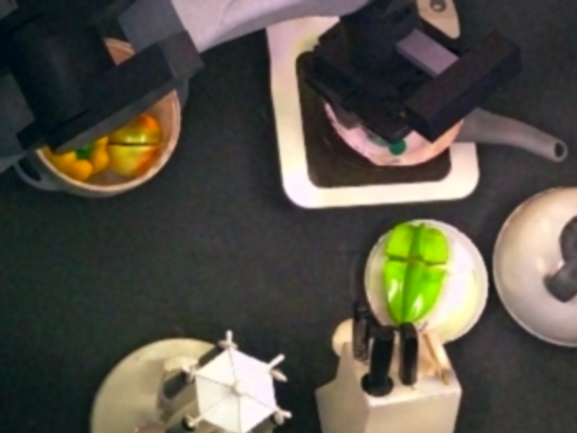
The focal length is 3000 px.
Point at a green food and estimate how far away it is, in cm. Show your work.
Location: (400, 280)
Edge pixels: (386, 291), (439, 294)
Span in pixels = sqrt((439 - 386)**2 + (294 - 291)**2) = 53 px
Physical span ~ 4.0 cm
Distance from the camera = focal length * physical span / span in pixels = 3000 * 4.0 / 53 = 226.4 cm
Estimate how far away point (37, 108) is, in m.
1.900
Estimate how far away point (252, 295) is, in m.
2.283
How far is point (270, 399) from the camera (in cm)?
206.9
